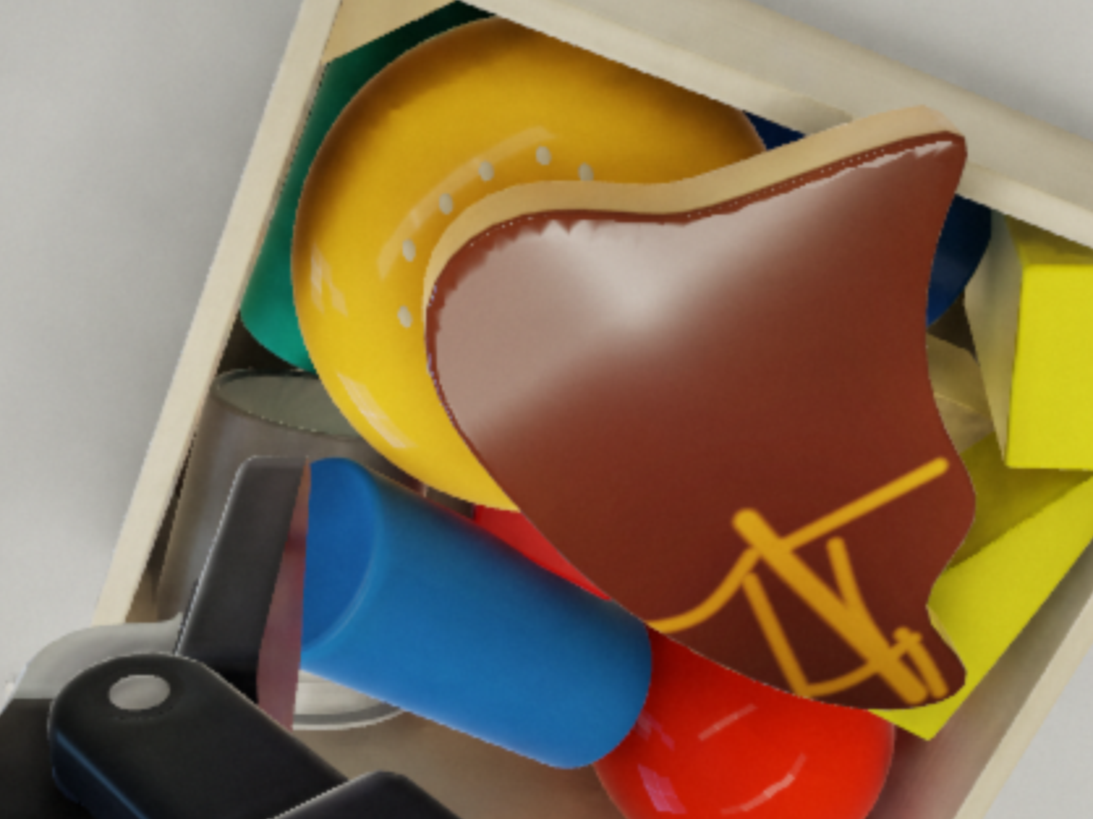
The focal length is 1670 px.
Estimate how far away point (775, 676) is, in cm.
22.2
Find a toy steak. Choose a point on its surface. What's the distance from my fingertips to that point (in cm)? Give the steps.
Where the fingertips would meet: pixel (733, 483), depth ≈ 17.2 cm
Toy steak: pixel (647, 438), depth ≈ 20.5 cm
Forward = object depth − fingertip depth = 20.5 − 17.2 = 3.3 cm
Right of the fingertips ≈ -0.6 cm
Down from the fingertips ≈ -0.3 cm
Total distance = √(forward² + right² + down²) = √(3.3² + (-0.6)² + (-0.3)²) = 3.4 cm
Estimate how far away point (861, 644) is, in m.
0.22
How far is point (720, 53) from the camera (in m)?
0.20
